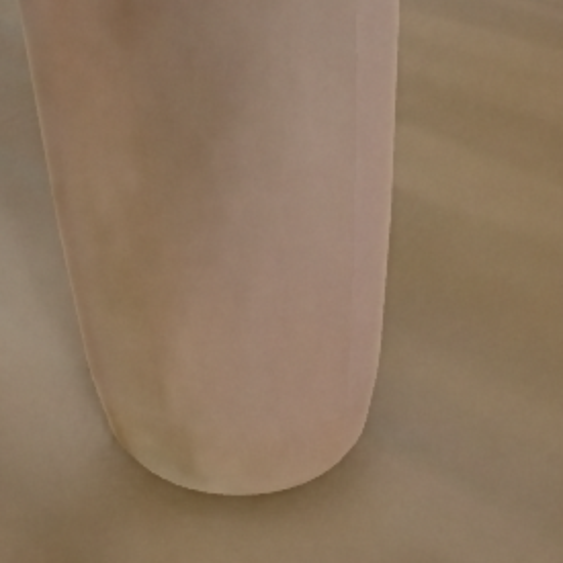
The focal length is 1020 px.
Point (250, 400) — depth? Roughly 17.0cm.
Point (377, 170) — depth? Roughly 16.4cm.
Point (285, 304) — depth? Roughly 16.1cm.
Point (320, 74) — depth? Roughly 14.6cm.
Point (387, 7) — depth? Roughly 15.4cm.
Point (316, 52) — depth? Roughly 14.4cm.
